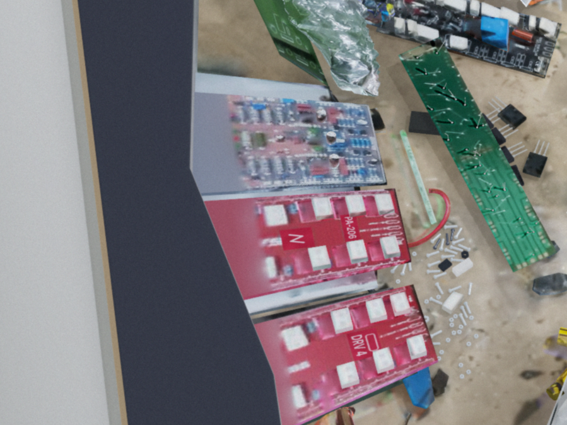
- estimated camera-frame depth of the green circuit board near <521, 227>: 238 cm
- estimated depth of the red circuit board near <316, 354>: 228 cm
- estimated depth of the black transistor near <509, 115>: 246 cm
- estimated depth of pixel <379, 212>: 237 cm
